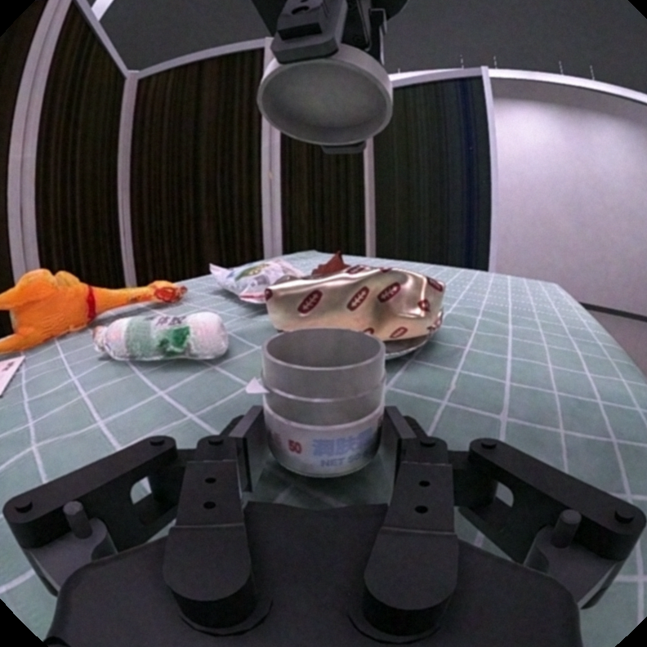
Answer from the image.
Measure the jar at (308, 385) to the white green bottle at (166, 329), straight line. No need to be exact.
16 cm
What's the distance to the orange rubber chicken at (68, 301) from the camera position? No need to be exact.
26 cm
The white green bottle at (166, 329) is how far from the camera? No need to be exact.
21 cm
